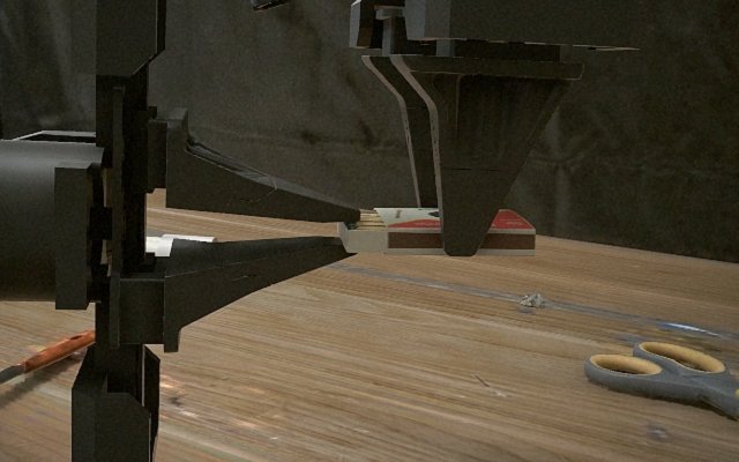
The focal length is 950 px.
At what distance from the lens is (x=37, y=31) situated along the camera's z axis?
54.84 inches

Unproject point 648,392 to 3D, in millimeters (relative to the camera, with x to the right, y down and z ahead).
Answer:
(164, 95, 562)

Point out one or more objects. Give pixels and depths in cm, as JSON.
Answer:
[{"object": "scissors", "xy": [669, 379], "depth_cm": 56.1}, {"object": "spoon", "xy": [42, 357], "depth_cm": 55.7}]

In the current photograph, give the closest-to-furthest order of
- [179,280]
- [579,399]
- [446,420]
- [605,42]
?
[605,42] < [179,280] < [446,420] < [579,399]

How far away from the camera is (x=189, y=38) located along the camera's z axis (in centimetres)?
126.0

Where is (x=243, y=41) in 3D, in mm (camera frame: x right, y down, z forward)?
(-161, -242, 1213)

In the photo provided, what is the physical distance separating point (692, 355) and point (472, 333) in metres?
0.148

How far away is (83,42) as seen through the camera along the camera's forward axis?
0.304 metres

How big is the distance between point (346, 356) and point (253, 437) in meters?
0.139

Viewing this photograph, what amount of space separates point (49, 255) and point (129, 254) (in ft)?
0.111

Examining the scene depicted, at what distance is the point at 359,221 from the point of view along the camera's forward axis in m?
0.355

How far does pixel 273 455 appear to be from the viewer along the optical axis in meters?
0.468

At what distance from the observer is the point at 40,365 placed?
1.811ft

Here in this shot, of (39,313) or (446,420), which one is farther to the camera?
(39,313)

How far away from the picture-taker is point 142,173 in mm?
332

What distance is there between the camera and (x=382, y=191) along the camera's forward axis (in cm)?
113.6

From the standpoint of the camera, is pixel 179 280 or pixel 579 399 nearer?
pixel 179 280

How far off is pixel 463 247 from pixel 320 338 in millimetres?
327
